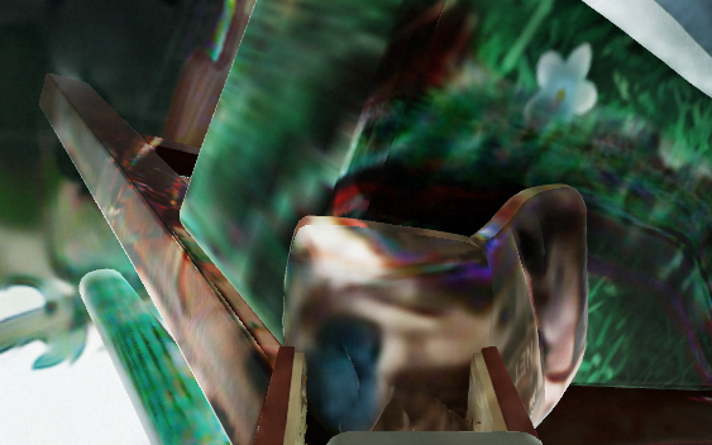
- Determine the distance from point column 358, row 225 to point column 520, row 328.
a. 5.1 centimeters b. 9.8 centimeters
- a.
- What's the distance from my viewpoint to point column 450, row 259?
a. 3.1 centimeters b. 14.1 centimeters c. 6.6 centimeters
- b.
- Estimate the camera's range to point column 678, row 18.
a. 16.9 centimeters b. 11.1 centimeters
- a.
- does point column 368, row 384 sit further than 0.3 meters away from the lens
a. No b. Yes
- a.
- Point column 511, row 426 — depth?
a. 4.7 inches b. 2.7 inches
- a.
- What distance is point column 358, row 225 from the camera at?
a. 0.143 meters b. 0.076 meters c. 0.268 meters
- a.
